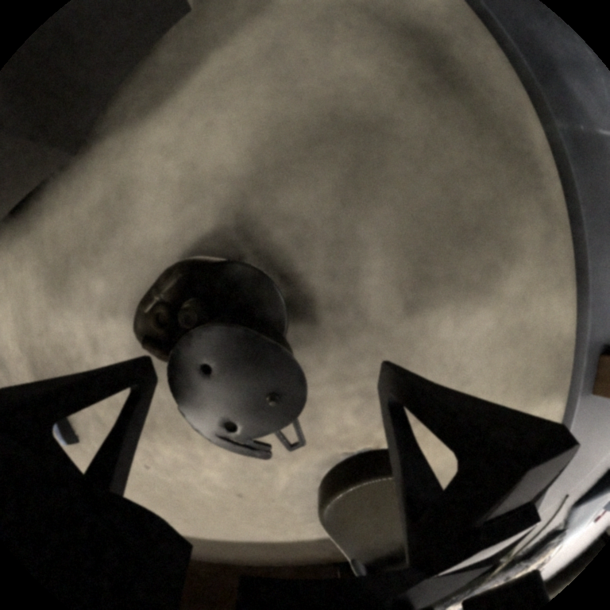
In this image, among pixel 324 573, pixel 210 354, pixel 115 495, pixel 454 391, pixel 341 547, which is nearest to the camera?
pixel 115 495

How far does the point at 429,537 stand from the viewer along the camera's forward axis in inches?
1.84

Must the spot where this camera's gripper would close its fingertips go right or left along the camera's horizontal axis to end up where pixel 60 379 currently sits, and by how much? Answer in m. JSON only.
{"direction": "left", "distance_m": 0.058}

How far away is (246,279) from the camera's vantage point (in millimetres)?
99

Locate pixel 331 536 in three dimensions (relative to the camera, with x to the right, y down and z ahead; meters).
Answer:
(0.019, 0.162, 0.135)

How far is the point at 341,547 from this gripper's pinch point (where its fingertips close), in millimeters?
165

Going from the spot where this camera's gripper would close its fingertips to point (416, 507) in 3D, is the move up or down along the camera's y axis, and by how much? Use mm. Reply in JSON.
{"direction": "down", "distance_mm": 36}

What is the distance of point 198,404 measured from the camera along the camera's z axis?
9.1 centimetres

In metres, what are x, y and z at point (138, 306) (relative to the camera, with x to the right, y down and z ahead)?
(-0.080, 0.001, 0.111)

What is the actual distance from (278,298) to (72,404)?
0.083 meters

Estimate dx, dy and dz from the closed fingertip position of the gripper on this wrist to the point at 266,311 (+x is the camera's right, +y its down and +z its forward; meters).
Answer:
(0.004, -0.026, -0.003)

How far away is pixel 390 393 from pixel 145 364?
0.327 feet

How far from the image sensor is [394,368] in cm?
8.8

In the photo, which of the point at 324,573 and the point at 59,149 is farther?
the point at 324,573

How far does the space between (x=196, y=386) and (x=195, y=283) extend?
4.0 centimetres

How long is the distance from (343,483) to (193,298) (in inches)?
5.03

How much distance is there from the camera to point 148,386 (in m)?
0.098

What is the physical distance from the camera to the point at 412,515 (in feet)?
0.198

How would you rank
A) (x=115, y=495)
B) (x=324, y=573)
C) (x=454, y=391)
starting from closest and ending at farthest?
1. (x=115, y=495)
2. (x=454, y=391)
3. (x=324, y=573)

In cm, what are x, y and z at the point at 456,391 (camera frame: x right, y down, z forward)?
(4.0, 2.3, 6.0)

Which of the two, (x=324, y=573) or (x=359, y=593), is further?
(x=324, y=573)

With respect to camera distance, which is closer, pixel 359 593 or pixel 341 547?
pixel 359 593

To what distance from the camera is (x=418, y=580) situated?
0.123ft

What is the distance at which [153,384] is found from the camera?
0.336 ft

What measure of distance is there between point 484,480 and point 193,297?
10.9 cm

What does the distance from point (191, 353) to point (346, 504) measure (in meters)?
0.138

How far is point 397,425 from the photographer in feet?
0.278
